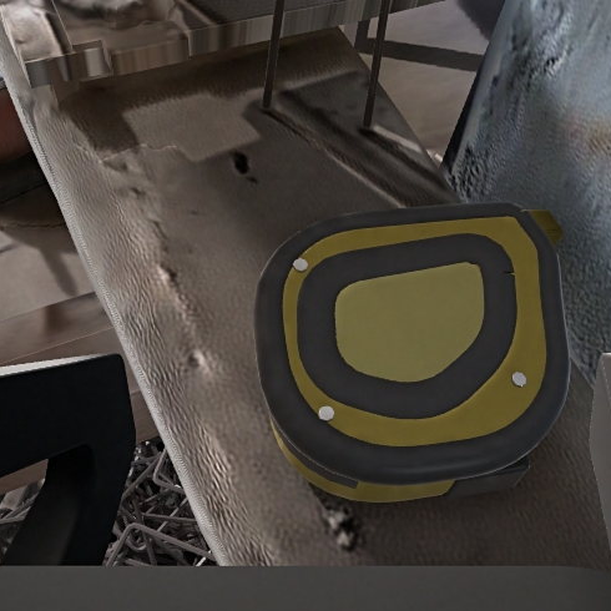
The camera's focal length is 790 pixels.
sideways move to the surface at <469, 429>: Right: 0.8 inches.
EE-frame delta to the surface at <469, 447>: Right: 0.8 inches; down: 1.5 inches; forward: 1.8 inches.
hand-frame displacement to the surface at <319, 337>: Left: 0.5 inches; down: 0.7 inches; forward: 2.4 inches.
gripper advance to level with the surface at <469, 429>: 2.0 inches.
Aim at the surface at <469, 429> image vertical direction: Down.
